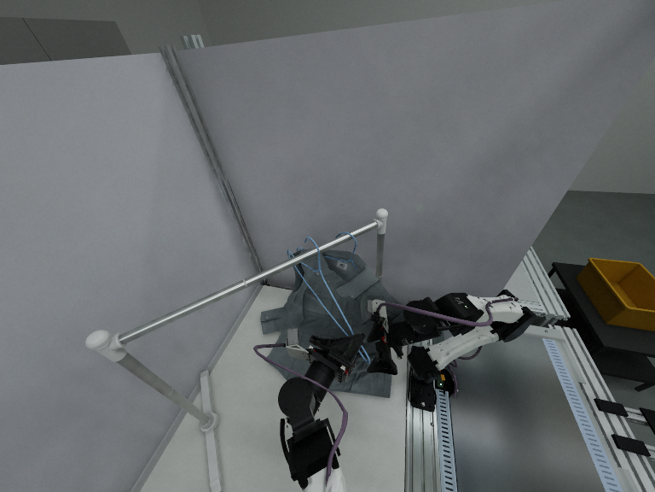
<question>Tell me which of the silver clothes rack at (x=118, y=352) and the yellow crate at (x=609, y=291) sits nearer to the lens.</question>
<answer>The silver clothes rack</answer>
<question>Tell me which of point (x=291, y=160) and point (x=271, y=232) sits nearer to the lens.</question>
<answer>Point (x=291, y=160)</answer>
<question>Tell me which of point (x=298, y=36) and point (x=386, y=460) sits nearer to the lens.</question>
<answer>Point (x=298, y=36)</answer>
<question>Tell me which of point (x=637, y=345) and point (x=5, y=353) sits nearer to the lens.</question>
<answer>Point (x=5, y=353)</answer>
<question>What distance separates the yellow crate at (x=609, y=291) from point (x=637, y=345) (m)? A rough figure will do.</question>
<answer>About 0.27 metres</answer>
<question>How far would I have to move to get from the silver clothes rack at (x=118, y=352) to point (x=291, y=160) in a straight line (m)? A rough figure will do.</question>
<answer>About 0.63 metres</answer>
